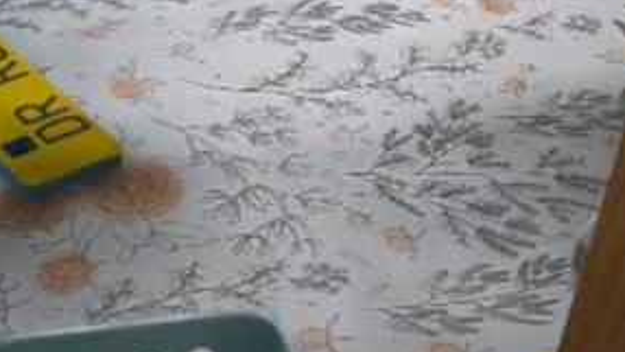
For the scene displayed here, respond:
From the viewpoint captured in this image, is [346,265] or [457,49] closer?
[346,265]

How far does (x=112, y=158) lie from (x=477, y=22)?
0.702 feet

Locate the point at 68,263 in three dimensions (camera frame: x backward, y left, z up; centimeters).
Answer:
(-54.5, 8.8, -3.2)

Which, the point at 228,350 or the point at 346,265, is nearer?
the point at 228,350

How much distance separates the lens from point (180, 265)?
0.551 m

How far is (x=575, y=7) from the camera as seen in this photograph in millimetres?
737

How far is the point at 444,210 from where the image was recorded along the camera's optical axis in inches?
23.44

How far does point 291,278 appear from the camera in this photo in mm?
553

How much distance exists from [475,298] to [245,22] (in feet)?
0.651

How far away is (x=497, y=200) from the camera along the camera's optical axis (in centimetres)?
60.5

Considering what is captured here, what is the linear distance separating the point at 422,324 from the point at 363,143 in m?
0.109

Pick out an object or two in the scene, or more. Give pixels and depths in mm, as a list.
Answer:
- roy plate [62, 151]: 583 mm

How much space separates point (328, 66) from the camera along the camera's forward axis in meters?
0.667

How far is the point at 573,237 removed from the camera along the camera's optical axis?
59.2cm

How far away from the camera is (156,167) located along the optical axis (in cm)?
59.5

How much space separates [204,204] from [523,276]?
0.416 ft

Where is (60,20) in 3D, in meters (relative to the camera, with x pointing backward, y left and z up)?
(-0.669, 0.113, 0.070)
